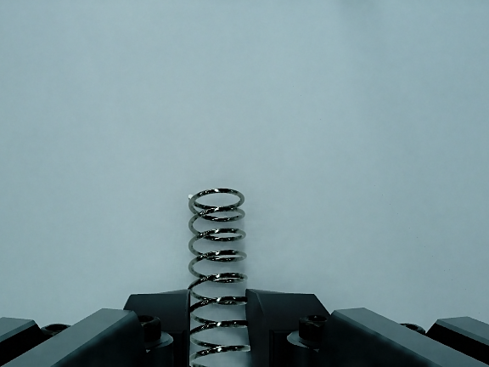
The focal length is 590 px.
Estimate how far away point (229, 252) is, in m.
0.151
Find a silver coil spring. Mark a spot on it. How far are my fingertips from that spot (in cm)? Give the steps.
Where the fingertips would meet: at (217, 299), depth ≈ 15.9 cm
Silver coil spring: at (192, 364), depth ≈ 14.7 cm
Forward = object depth − fingertip depth = 14.7 − 15.9 = -1.2 cm
Right of the fingertips ≈ -0.7 cm
Down from the fingertips ≈ 1.4 cm
Total distance = √(forward² + right² + down²) = √((-1.2)² + (-0.7)² + 1.4²) = 2.0 cm
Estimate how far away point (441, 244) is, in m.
0.169
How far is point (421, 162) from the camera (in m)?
0.180
